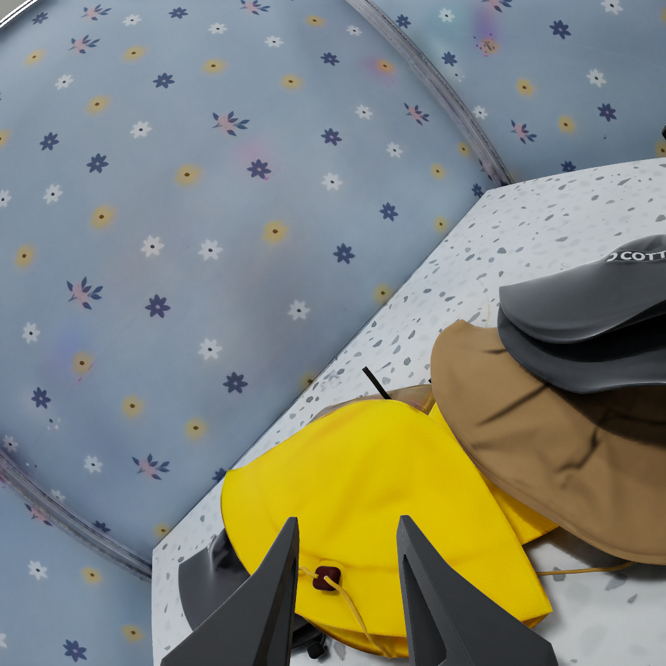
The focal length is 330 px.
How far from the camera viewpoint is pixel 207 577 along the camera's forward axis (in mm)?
334

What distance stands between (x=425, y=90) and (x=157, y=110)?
0.585 metres

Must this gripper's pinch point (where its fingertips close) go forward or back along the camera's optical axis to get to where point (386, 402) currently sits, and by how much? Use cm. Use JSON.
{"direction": "forward", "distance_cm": 15.3}

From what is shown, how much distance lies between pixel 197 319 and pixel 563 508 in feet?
1.715

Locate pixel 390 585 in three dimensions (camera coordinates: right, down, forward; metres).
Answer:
(0.034, 0.148, 0.156)

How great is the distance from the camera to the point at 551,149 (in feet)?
1.814

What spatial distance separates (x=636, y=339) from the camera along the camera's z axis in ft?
0.515

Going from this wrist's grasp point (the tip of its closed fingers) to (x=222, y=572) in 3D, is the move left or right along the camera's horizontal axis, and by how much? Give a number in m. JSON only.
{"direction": "left", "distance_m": 0.139}

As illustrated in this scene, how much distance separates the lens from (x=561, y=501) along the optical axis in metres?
0.140

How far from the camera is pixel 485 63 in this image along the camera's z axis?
0.496 metres

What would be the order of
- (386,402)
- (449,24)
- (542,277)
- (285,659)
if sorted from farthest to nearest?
1. (449,24)
2. (542,277)
3. (386,402)
4. (285,659)

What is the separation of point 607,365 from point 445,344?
0.173 meters

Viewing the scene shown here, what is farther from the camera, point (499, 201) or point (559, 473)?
point (499, 201)

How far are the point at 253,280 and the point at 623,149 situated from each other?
30.35 inches

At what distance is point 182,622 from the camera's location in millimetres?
301

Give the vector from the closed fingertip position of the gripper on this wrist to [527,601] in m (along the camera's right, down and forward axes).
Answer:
(0.099, 0.072, 0.005)

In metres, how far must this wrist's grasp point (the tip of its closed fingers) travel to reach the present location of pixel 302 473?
0.157

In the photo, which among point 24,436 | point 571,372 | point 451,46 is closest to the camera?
point 571,372

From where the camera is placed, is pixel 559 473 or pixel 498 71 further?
pixel 498 71

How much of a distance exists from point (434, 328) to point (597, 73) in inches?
23.23

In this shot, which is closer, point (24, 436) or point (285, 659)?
point (285, 659)

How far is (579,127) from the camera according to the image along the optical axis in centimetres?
45.6

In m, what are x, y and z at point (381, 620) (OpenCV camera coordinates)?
(0.028, 0.167, 0.142)

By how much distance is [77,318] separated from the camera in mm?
432

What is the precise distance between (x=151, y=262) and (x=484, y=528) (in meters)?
0.544

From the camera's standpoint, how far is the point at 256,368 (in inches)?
21.62

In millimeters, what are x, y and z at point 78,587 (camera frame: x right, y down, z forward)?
(-419, 419, 317)
